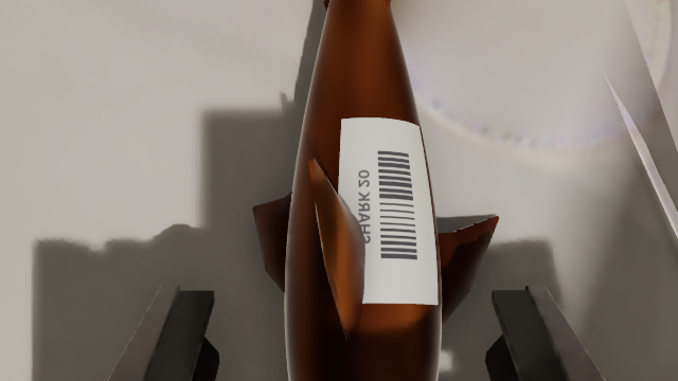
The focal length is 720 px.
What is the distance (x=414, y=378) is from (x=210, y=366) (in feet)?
0.146

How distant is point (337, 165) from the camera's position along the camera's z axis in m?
0.165

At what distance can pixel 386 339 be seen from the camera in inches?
6.07

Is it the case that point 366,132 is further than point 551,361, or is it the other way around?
point 366,132

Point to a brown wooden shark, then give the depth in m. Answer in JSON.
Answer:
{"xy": [354, 285], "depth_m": 0.150}

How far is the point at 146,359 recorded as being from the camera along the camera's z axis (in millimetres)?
135

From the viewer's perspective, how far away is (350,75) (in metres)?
0.172

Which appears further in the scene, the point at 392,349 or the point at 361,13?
the point at 361,13

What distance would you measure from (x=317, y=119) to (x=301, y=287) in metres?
0.040

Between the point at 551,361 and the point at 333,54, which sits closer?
the point at 551,361

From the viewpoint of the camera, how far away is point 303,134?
177 mm

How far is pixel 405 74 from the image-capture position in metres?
0.178

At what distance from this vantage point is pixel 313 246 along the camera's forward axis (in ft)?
0.532

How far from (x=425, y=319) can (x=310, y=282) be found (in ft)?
0.087

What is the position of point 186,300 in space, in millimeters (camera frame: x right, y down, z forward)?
(-33, 23, 155)

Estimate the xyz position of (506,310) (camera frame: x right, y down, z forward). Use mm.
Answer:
(35, 25, 151)

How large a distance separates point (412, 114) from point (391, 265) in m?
0.039

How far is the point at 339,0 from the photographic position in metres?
0.183
